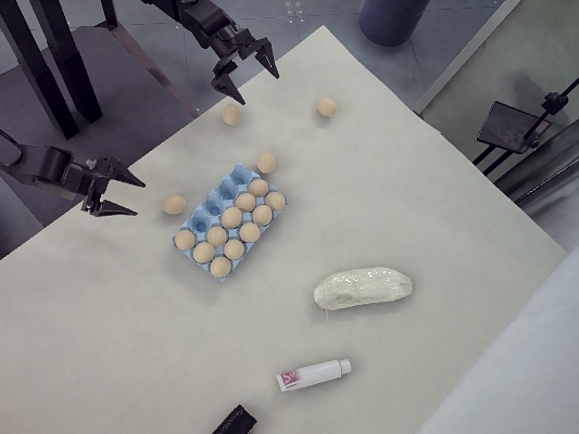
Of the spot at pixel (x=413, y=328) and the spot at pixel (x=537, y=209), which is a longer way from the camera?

spot at pixel (x=537, y=209)

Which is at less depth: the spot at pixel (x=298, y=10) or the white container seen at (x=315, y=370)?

white container seen at (x=315, y=370)

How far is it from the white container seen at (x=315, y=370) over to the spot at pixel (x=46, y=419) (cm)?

51.7

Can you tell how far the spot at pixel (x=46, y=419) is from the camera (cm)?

98.4

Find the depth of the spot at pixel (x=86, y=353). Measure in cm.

103.3

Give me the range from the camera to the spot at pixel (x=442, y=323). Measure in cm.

115.5

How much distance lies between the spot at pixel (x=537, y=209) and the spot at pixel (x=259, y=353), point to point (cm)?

106.9

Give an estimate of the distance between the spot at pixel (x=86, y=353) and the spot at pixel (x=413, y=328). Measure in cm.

67.0

